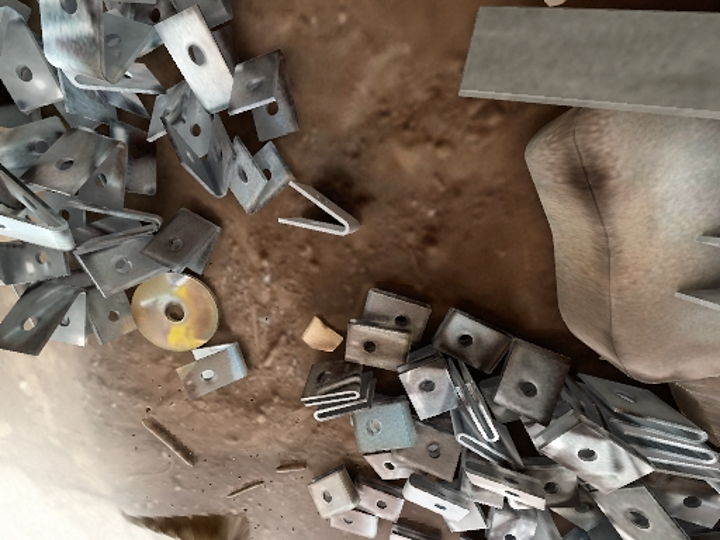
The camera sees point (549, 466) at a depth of fifteen centimetres.
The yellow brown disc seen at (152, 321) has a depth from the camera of nineteen centimetres.
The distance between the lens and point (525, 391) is fifteen centimetres.
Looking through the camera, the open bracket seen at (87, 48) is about eleven centimetres away.
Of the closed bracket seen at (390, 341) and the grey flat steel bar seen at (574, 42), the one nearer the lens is the grey flat steel bar.
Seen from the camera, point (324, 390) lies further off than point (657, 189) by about seven centimetres.
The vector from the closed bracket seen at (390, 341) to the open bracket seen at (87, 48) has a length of twenty-one centimetres.
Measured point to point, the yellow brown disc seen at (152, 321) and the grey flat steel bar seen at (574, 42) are twenty-nine centimetres apart.
